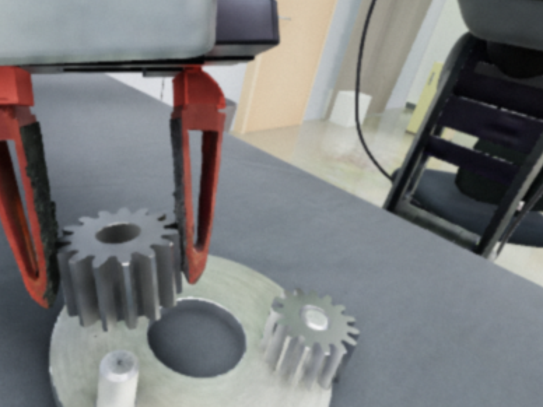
> Can you tell how far pixel <514, 37> is from the camera?
A) 2505 mm
B) 5468 mm
C) 1148 mm
D) 526 mm
D
> Based on this photo, what's the distance between the silver planetary gear at pixel <144, 260> and pixel <9, 305>?
A) 228 mm
B) 121 mm
B
> Using depth, how far is pixel <266, 354> from pixel <7, 253>?
A) 969 mm
B) 535 mm
C) 295 mm
D) 163 mm
D
